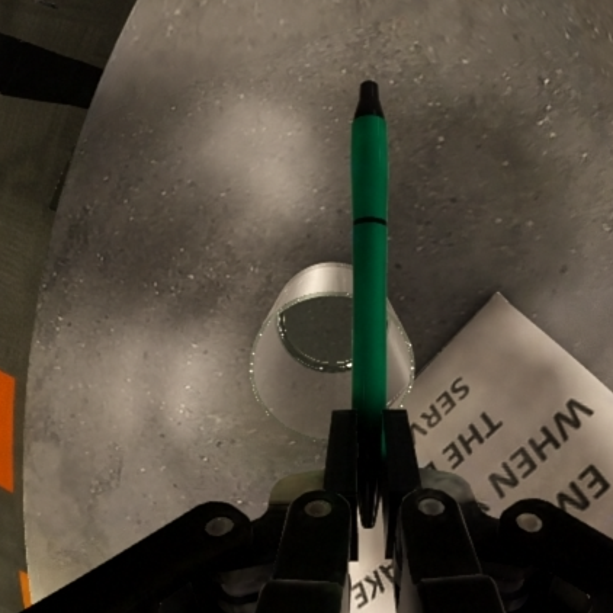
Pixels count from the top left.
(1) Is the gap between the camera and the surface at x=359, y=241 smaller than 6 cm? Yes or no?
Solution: no
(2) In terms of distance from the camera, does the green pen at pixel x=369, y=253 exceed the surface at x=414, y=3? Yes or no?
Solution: no
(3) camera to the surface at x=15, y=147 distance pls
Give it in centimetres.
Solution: 122.2 cm
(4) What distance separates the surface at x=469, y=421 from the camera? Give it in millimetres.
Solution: 244 mm
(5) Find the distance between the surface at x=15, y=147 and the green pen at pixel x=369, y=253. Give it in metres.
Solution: 1.559 m
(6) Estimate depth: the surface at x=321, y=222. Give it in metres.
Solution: 0.286 m
